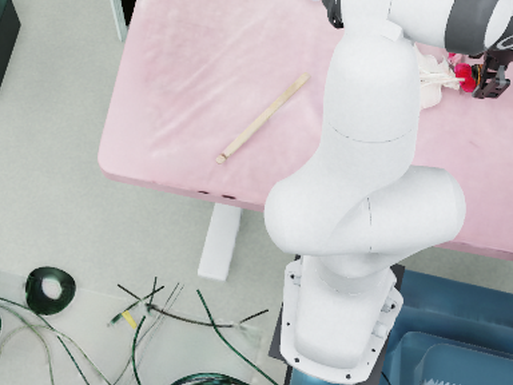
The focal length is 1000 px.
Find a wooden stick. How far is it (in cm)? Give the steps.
Location: (246, 133)
Opposite edges: (217, 162), (309, 73)
Size in pixels = sqrt((309 - 217)^2 + (162 - 73)^2) = 128 px
Physical size ≈ 23.7 cm
Depth = focal length * physical size / size in pixels = 1000 * 23.7 / 128 = 185.2 cm
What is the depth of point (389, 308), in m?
1.533
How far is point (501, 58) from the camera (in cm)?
158.3
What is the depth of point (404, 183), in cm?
126.3
